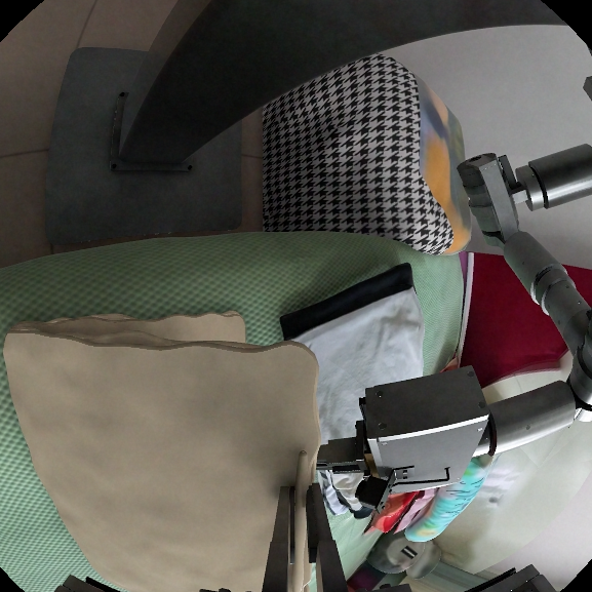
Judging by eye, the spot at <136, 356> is 0.107 m from the camera.
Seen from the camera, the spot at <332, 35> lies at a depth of 0.158 m.
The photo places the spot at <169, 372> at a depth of 0.109 m.
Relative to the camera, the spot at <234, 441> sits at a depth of 0.112 m.
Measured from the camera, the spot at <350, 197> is 0.562 m away.
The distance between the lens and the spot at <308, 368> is 0.112 m.
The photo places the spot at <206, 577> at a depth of 0.116 m.
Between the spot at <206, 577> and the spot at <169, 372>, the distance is 0.178 m.
